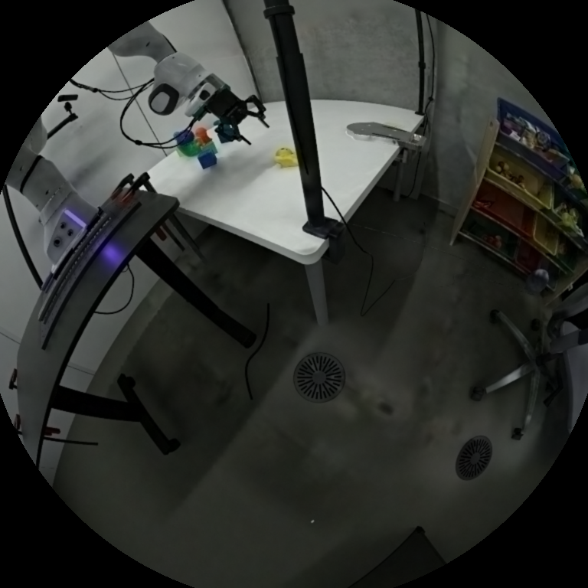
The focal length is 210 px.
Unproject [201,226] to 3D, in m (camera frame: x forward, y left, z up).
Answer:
(1.429, 0.683, 0.502)

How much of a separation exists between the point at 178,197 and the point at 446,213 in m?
1.55

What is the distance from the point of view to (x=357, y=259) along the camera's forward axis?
108.0 centimetres

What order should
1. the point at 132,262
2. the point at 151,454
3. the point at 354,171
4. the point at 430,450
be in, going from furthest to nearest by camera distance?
the point at 132,262 → the point at 151,454 → the point at 430,450 → the point at 354,171

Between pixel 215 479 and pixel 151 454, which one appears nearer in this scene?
pixel 215 479

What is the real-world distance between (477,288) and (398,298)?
1.657ft

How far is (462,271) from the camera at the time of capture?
3.031 ft

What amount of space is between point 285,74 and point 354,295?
3.043 ft

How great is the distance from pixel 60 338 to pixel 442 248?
1.60m

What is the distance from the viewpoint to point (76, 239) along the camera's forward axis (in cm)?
31.9

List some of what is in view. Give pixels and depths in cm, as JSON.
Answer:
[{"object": "grey metal plate", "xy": [409, 139], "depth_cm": 49.5}, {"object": "yellow toy", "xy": [292, 160], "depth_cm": 48.9}]

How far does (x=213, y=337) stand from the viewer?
3.329 ft

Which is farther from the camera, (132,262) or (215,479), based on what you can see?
(132,262)

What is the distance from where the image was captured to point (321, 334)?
3.039 ft

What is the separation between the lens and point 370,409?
0.73 metres

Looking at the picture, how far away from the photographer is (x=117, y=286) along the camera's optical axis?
104.7 centimetres

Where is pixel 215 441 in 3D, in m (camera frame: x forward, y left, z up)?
(0.756, 0.352, -0.662)

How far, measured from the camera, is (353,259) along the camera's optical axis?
108.5 cm
